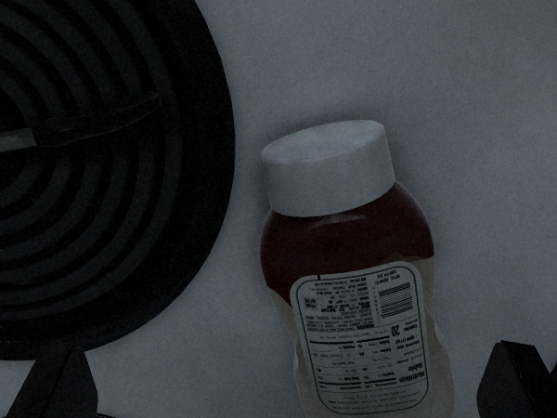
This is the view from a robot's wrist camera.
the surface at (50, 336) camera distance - 26.0cm.
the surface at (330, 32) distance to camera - 21.2cm.
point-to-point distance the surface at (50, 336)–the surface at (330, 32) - 20.9cm.
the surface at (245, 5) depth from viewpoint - 20.7cm.
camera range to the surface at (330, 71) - 21.9cm.
